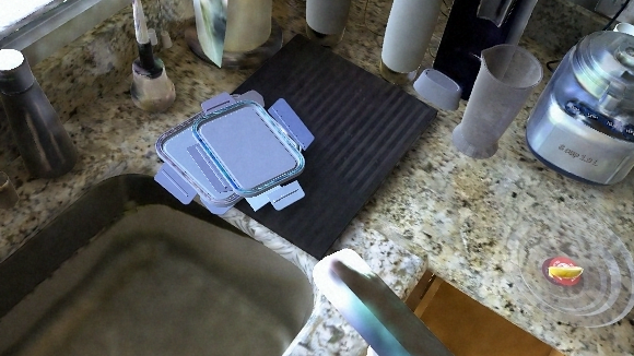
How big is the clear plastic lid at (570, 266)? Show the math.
Physical size ≈ 22.1 cm
Edge pixels: (520, 216), (622, 317)
Size in pixels = √((622 − 520)² + (317 − 216)²) = 144 px
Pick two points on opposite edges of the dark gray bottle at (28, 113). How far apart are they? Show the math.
Physical size ≈ 6.0 cm
Edge pixels: (9, 123), (50, 103)
Size in pixels = √((50 − 9)² + (123 − 103)²) = 46 px
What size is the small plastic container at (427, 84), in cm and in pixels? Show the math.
Physical size ≈ 9.1 cm
Edge pixels: (418, 77), (459, 101)
Size in pixels = √((459 − 418)² + (101 − 77)²) = 48 px
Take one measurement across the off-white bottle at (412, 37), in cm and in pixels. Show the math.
Physical size ≈ 8.1 cm
Edge pixels: (386, 30), (429, 42)
Size in pixels = √((429 − 386)² + (42 − 30)²) = 45 px
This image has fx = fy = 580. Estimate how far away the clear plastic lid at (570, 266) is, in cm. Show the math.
Distance from the camera = focal length × physical size / size in pixels = 580 × 22.1 / 144 = 89.0 cm
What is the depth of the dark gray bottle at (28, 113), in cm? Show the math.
Distance from the camera = focal length × physical size / size in pixels = 580 × 6.0 / 46 = 75.7 cm
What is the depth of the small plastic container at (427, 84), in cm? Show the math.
Distance from the camera = focal length × physical size / size in pixels = 580 × 9.1 / 48 = 110.0 cm
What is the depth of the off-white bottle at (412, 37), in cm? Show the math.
Distance from the camera = focal length × physical size / size in pixels = 580 × 8.1 / 45 = 104.4 cm
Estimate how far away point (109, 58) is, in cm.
95.9
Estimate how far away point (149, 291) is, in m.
1.07
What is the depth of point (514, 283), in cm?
92.3
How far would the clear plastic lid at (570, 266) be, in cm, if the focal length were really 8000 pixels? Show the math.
Distance from the camera = focal length × physical size / size in pixels = 8000 × 22.1 / 144 = 1227.8 cm
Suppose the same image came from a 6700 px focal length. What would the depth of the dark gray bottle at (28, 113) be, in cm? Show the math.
Distance from the camera = focal length × physical size / size in pixels = 6700 × 6.0 / 46 = 873.9 cm
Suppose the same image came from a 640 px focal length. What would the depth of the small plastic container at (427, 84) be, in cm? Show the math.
Distance from the camera = focal length × physical size / size in pixels = 640 × 9.1 / 48 = 121.3 cm
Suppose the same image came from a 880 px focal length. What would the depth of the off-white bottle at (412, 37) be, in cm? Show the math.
Distance from the camera = focal length × physical size / size in pixels = 880 × 8.1 / 45 = 158.4 cm
